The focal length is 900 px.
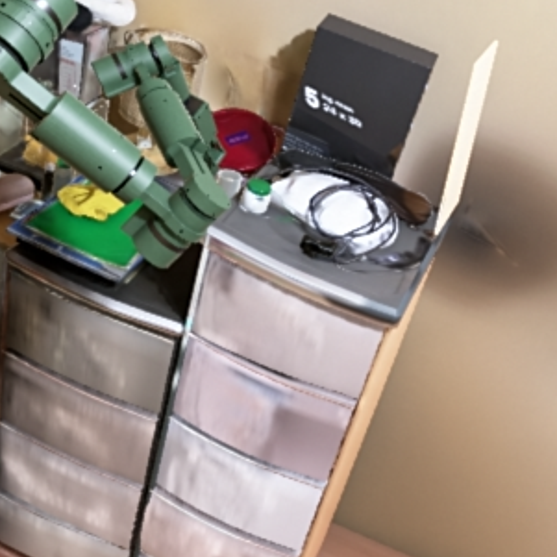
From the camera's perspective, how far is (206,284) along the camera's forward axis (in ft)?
5.366

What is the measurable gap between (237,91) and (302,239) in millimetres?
531

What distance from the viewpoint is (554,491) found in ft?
7.171

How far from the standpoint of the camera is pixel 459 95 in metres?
1.789

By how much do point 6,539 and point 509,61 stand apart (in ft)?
5.206

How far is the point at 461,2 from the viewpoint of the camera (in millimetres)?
1699

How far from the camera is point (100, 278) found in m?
1.760

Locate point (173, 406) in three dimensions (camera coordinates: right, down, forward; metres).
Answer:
(-0.205, 0.252, 1.824)

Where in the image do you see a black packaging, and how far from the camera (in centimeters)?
(358, 80), 171.0 centimeters

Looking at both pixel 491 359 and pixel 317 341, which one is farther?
pixel 491 359

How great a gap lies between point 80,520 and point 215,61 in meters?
1.059

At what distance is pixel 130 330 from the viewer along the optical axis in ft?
5.732

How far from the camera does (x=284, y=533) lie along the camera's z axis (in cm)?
187.5

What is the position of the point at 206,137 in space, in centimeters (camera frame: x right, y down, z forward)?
(-12.4, -24.8, 159.6)

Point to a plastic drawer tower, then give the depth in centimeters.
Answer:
(272,339), 163.3 centimeters

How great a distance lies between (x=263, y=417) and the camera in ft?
5.639

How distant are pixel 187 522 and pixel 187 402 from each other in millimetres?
314

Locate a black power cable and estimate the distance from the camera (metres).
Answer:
(324, 247), 1.586 metres
